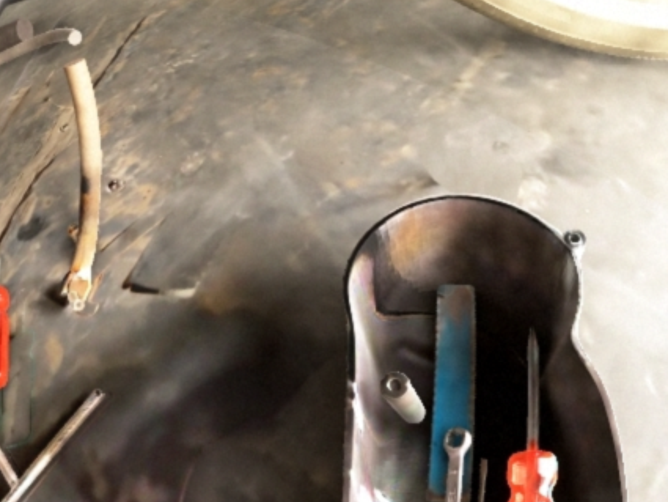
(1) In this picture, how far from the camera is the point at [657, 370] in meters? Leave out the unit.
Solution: 0.26
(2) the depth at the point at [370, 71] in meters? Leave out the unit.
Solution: 0.48
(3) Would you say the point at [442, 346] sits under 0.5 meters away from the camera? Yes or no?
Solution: Yes
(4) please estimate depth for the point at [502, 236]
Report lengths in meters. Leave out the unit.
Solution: 0.28
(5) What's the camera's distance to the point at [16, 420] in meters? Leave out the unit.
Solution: 0.32
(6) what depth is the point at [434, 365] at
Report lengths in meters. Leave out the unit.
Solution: 0.28
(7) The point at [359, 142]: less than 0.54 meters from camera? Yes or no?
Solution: Yes
